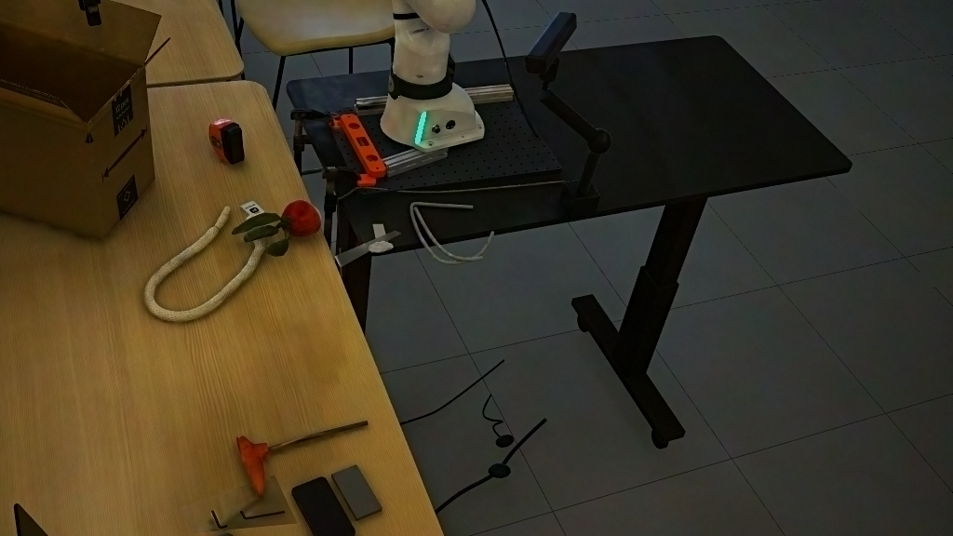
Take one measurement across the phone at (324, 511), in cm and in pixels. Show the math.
Real size: about 5.7 cm
Edge pixels: (306, 521), (339, 503)
Apparent size = sqrt((339 - 306)^2 + (521 - 503)^2) = 38 px
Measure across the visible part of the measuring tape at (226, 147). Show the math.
Real size: about 8.9 cm
Edge pixels: (223, 119), (228, 162)
Apparent size = sqrt((228 - 223)^2 + (162 - 119)^2) = 43 px
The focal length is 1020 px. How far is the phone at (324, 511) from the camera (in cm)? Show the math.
Depth = focal length * real size / apparent size = 1020 * 5.7 / 38 = 153.0 cm
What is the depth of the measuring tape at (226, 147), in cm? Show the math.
Depth = focal length * real size / apparent size = 1020 * 8.9 / 43 = 211.1 cm
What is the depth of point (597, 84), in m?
2.496
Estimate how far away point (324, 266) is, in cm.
193.3
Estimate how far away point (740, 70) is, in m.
2.643
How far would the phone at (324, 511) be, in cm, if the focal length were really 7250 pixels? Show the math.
Depth = focal length * real size / apparent size = 7250 * 5.7 / 38 = 1087.5 cm
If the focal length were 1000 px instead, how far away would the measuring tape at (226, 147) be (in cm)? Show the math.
Depth = focal length * real size / apparent size = 1000 * 8.9 / 43 = 207.0 cm
